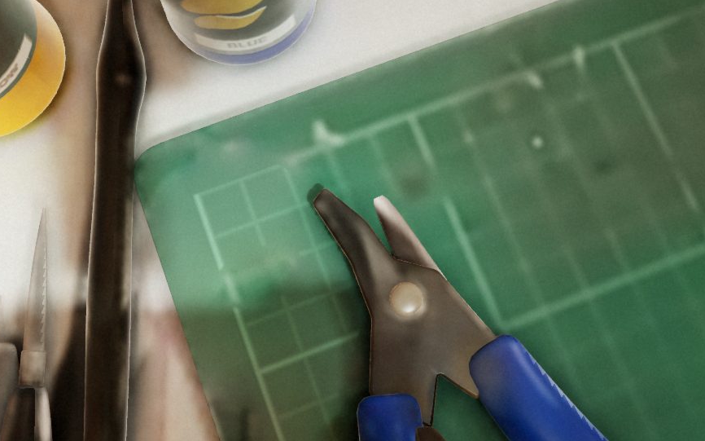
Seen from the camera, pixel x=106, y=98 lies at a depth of 13.5 cm.
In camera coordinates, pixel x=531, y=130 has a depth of 14.1 cm.
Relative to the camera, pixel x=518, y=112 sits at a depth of 14.2 cm.
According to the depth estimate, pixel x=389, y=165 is 13.9 cm from the camera.
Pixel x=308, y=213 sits 13.6 cm from the camera.
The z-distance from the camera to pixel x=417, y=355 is 12.6 cm.
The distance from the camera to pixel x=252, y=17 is 12.3 cm.
